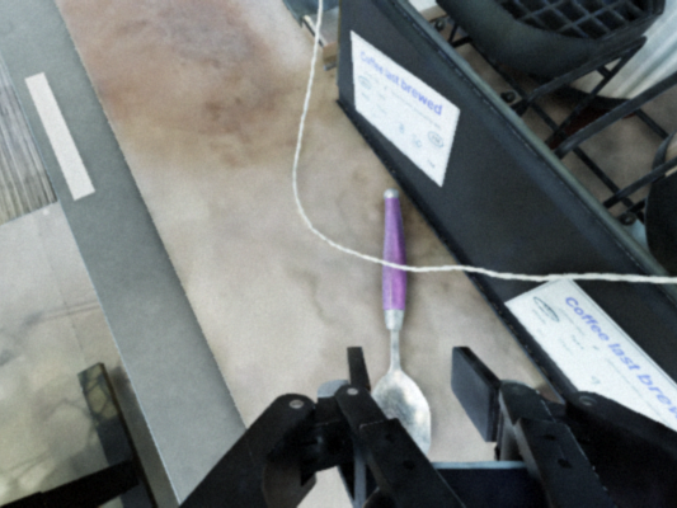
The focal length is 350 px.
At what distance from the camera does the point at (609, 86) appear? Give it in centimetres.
Approx. 26.0 cm
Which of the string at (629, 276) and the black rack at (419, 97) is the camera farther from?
The black rack
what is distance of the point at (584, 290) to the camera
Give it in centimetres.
Approx. 15.3 cm
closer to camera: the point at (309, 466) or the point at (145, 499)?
The point at (309, 466)
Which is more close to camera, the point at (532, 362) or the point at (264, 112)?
The point at (532, 362)
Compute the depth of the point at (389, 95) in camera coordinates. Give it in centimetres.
Approx. 20.8 cm
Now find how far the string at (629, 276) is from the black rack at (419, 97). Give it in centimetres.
Approx. 12.3 cm
